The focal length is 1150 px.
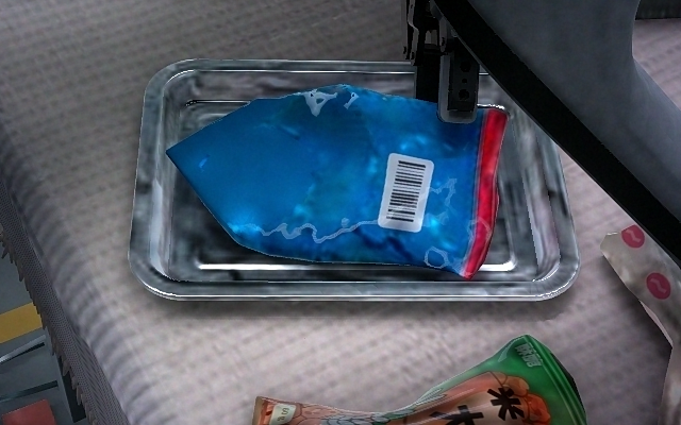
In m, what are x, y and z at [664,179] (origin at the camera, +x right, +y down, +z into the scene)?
(0.110, -0.011, 0.389)

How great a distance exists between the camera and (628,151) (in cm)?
38.1

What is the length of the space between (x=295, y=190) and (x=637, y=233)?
19.5 cm

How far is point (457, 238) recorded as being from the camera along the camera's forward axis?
0.648 meters

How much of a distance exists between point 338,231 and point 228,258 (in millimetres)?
67

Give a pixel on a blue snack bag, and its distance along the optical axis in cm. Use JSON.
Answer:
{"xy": [352, 172], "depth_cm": 66.0}

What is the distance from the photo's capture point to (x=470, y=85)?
64.8 cm

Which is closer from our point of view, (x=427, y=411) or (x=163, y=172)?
(x=427, y=411)

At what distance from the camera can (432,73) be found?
0.701 meters

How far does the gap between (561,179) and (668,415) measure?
6.30 inches

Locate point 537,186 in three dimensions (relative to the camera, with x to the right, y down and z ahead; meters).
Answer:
(0.118, -0.016, 0.686)

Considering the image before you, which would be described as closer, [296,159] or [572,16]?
[572,16]

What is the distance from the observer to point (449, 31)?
646 mm

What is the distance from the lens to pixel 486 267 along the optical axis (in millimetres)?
658

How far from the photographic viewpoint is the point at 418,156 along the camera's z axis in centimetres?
66.4

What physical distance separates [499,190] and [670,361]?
0.498 feet

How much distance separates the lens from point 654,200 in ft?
1.294
